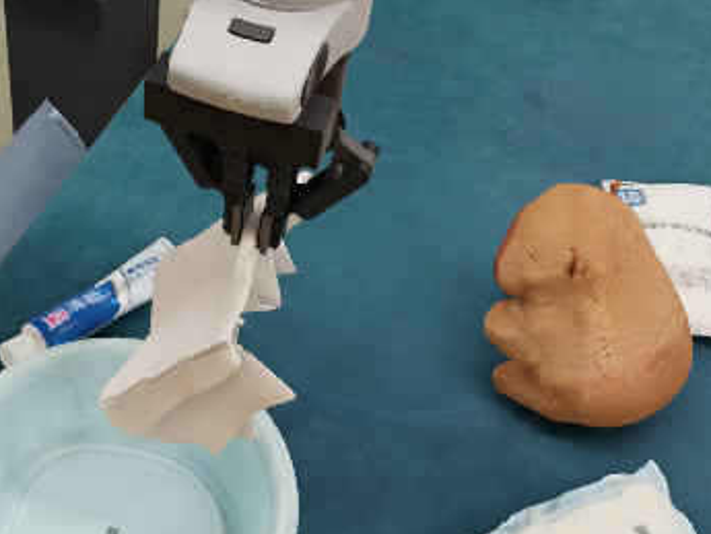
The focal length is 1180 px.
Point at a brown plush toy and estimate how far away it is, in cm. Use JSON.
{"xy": [608, 347], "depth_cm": 91.3}
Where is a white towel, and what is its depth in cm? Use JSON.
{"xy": [188, 401], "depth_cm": 74.2}
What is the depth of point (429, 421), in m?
0.98
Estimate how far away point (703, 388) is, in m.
1.02
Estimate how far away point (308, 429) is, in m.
0.97
